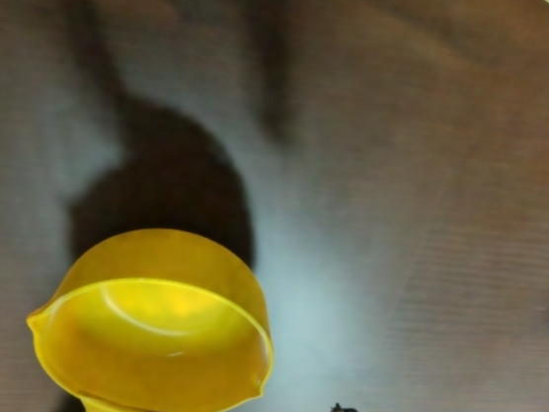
* **pixel (73,206) depth (centimetres):** 12
* **pixel (274,308) vs pixel (284,110) nearer:** pixel (284,110)
* **est. distance pixel (445,83) to the yellow measuring scoop seen at (197,355) (centimetres):** 12
* **farther item, the yellow measuring scoop seen at (197,355) vs pixel (412,72):** yellow measuring scoop seen at (197,355)
* **pixel (145,176) depth estimate (centimetres):** 12
* **pixel (445,83) z distance from camera (centimetres):** 12
